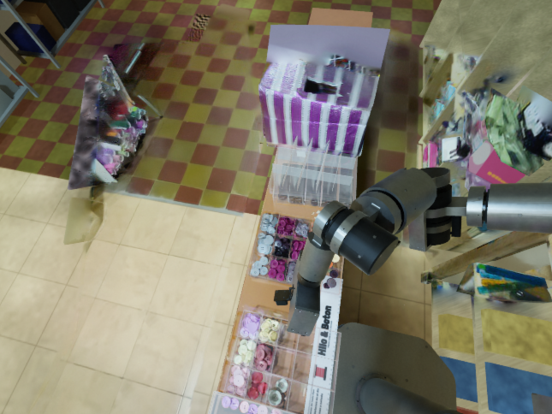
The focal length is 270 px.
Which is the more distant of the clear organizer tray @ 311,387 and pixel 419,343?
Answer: pixel 419,343
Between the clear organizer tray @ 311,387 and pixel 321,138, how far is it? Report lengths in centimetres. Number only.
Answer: 64.8
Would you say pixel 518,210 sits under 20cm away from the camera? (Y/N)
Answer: N.
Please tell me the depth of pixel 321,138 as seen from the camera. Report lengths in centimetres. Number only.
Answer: 79.9
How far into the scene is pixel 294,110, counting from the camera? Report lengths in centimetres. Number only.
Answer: 75.4
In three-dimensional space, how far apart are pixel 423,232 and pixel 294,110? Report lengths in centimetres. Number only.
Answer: 45.1
